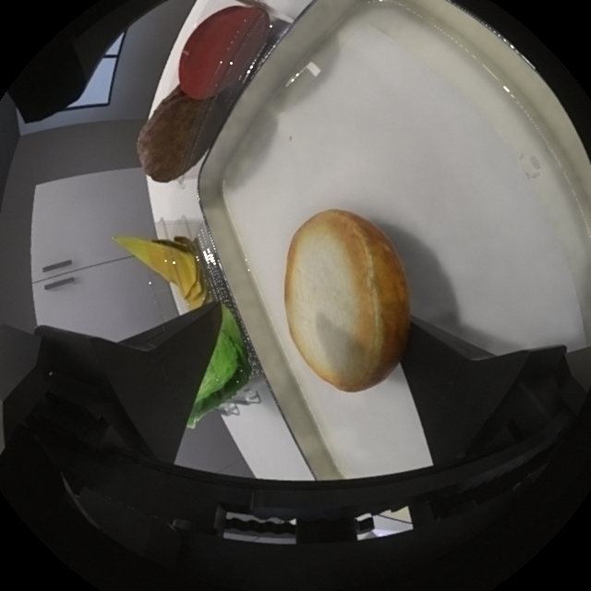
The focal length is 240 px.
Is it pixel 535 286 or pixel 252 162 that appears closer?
pixel 535 286

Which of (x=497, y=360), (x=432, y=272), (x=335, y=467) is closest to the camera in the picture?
(x=497, y=360)

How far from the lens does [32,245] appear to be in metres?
0.445

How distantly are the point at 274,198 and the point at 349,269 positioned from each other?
111 millimetres

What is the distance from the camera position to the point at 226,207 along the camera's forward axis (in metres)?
0.235

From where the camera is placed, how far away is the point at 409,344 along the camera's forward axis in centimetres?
9.3

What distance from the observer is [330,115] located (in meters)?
0.124

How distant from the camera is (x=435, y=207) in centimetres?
10.0

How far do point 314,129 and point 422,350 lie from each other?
0.145 m

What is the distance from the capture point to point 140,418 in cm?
5.0

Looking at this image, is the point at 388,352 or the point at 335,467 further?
the point at 335,467

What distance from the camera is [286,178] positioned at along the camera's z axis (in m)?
0.166

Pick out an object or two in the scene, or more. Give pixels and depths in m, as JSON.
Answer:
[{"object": "plain hamburger bun", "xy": [357, 307], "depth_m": 0.097}, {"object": "red tomato slice", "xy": [199, 46], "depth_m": 0.082}, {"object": "brown hamburger patty", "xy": [162, 126], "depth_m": 0.133}]

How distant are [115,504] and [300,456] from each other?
31.9cm

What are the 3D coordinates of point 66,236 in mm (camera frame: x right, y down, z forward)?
(-752, -192, 531)

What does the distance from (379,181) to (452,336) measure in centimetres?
8.8

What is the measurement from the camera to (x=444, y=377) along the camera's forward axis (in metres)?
0.070

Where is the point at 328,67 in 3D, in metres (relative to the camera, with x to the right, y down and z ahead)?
(0.022, -0.150, 0.110)
